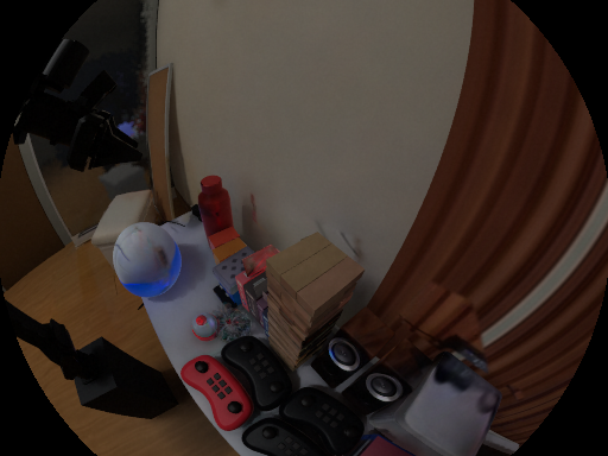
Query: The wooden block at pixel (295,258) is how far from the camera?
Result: 8.7 inches.
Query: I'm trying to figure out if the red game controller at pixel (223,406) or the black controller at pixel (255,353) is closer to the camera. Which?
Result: The red game controller.
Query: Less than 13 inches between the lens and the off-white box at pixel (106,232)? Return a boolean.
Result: False
